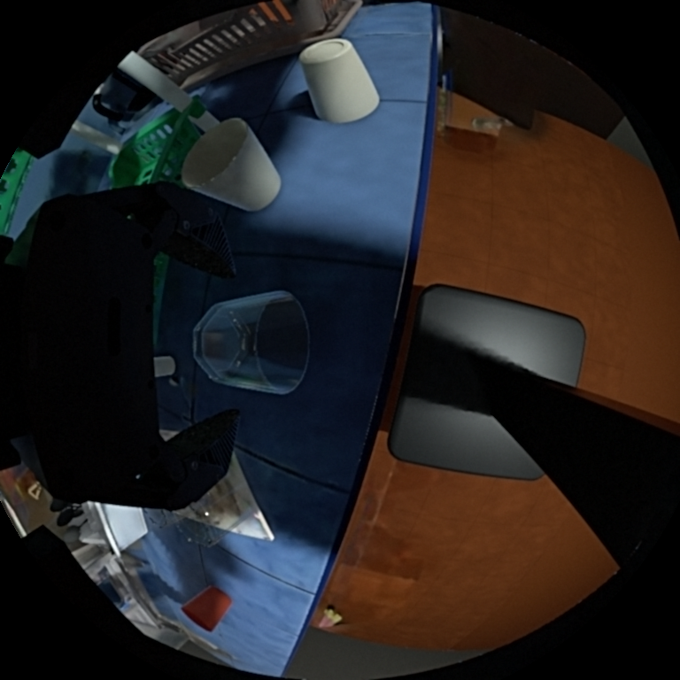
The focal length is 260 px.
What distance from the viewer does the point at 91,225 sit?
1.59 inches

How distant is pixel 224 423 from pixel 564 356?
0.907m

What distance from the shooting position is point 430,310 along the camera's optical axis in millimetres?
728

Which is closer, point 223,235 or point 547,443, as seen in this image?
point 223,235

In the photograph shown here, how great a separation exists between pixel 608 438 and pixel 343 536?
345 mm

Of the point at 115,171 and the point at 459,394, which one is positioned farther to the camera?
the point at 459,394

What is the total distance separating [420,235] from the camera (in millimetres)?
191

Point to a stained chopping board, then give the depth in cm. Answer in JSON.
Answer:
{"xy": [252, 524], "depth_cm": 23.7}

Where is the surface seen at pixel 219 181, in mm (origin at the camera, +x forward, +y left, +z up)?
(159, 93, 123)

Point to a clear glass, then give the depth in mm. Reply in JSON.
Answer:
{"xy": [245, 336], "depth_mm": 152}

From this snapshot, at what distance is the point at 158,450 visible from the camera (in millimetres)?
67

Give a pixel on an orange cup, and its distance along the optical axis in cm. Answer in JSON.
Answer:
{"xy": [218, 605], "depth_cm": 24.3}

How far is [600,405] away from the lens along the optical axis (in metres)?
0.223

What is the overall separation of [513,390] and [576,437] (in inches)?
12.11

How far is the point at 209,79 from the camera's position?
27.0 centimetres

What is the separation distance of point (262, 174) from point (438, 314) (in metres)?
0.646

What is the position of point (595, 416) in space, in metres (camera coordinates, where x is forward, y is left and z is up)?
(0.222, -0.354, -0.106)

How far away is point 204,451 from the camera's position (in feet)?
0.366

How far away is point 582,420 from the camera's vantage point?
25.1 centimetres

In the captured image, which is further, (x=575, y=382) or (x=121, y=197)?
(x=575, y=382)
